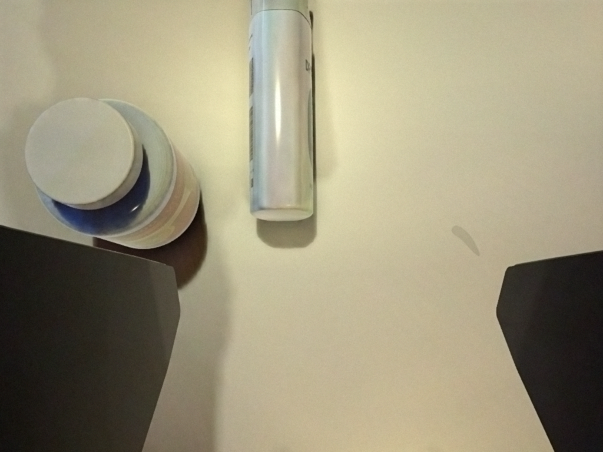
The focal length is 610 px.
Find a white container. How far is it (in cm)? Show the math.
Position in the image: (273, 60)
Endpoints: (280, 10), (281, 220)
Apparent span = √((281 − 280)² + (220 − 10)²) = 210 px
Real span ≈ 9.6 cm
Depth = focal length × real span ÷ apparent span = 610 × 9.6 ÷ 210 = 27.9 cm
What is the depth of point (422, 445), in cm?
29.7
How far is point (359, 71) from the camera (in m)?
0.320
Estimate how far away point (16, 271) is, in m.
0.053
